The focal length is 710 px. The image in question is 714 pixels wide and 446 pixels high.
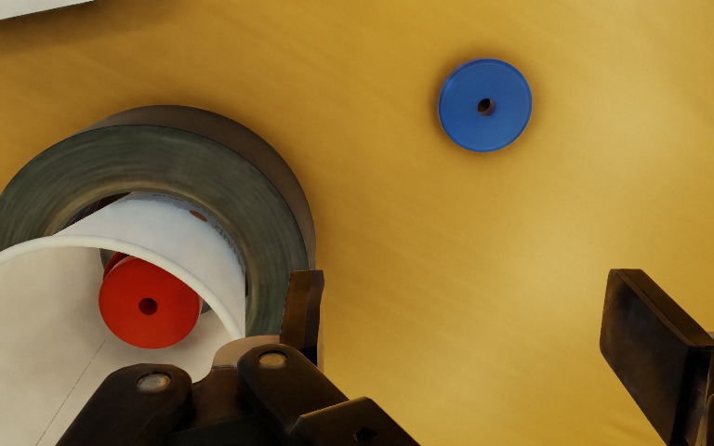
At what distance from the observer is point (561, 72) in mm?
288

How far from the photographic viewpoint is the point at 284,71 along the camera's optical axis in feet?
0.934

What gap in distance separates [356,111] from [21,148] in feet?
0.453

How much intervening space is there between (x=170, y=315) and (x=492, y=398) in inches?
6.27

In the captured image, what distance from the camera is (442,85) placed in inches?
11.18

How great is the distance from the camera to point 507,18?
0.919 feet

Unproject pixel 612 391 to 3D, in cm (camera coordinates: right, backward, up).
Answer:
(12.1, -33.7, -8.0)

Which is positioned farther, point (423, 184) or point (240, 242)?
point (423, 184)

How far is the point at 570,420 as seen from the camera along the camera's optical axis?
0.342m

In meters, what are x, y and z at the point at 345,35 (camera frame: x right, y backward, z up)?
(-0.005, -0.281, 0.074)

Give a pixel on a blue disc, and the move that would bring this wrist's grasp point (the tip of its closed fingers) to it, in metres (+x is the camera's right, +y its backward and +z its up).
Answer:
[515,114], offset (0.038, -0.112, 0.060)

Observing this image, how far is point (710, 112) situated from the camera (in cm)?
29.4

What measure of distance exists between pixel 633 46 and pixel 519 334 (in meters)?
0.133

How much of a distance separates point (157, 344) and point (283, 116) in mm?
102

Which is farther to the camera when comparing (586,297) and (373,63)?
(586,297)

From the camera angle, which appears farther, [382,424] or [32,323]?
[32,323]

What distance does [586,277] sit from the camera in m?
0.318

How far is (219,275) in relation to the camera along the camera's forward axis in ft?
0.737
